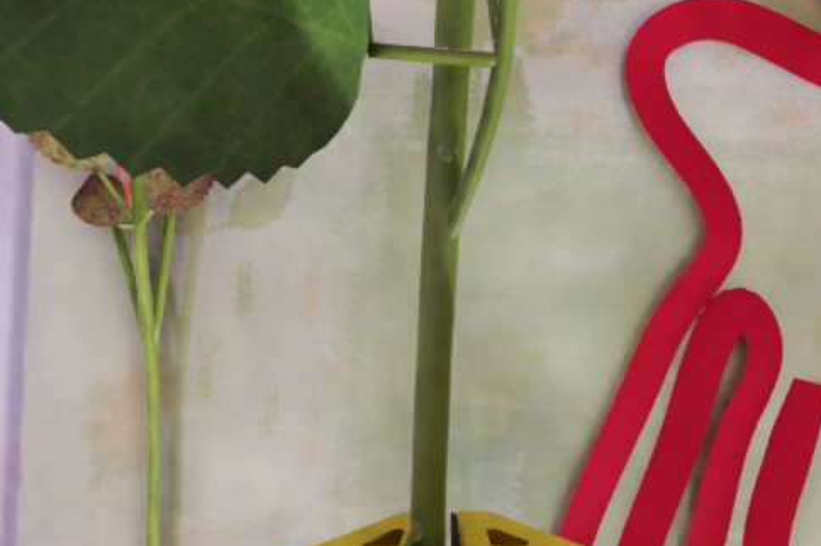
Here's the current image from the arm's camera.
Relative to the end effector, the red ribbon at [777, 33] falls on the right.
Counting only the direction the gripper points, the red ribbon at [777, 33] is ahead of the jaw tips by 11 cm.
